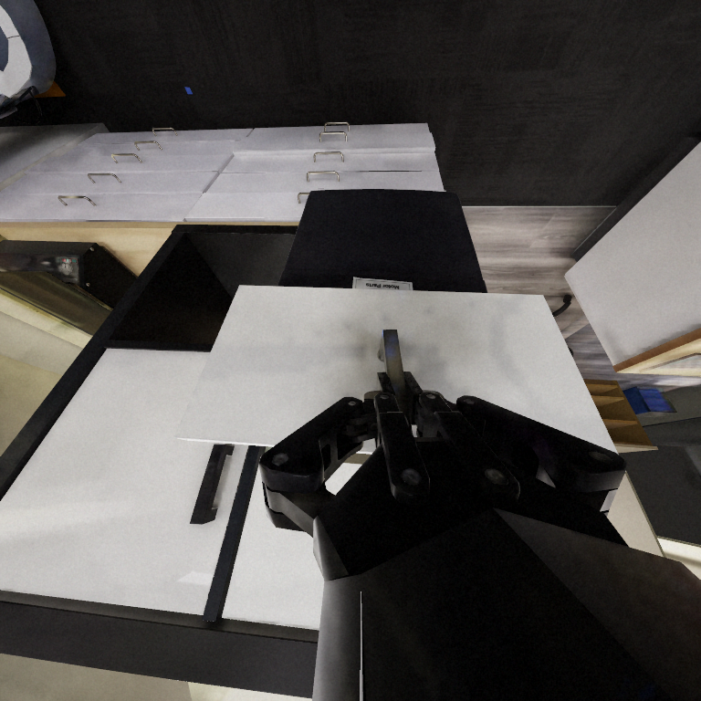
- The counter drawer at (x=57, y=213) — depth?
1: 1276 mm
2: 2343 mm
3: 4300 mm
4: 695 mm
- 4
- The spot at pixel (x=420, y=463) further away than the spot at pixel (x=149, y=5)?
1: Yes
2: No
- 2
- Camera distance of the spot at pixel (x=653, y=352)?
1: 1949 mm
2: 547 mm
3: 1033 mm
- 3
